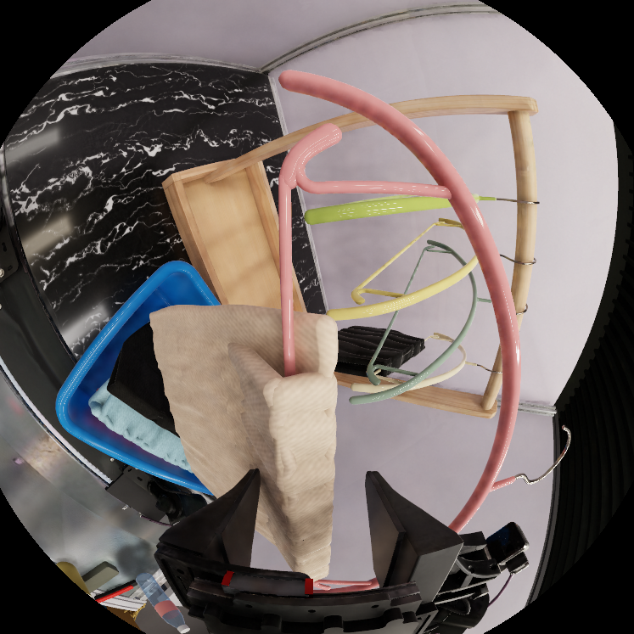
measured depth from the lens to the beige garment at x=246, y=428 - 13.0 centimeters
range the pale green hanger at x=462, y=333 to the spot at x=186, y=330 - 30.0 centimeters
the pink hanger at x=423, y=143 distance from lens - 6.5 centimeters
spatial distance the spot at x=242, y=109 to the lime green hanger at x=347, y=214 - 60.0 centimeters
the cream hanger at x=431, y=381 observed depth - 31.8 centimeters
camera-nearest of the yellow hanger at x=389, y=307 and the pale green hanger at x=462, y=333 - the yellow hanger
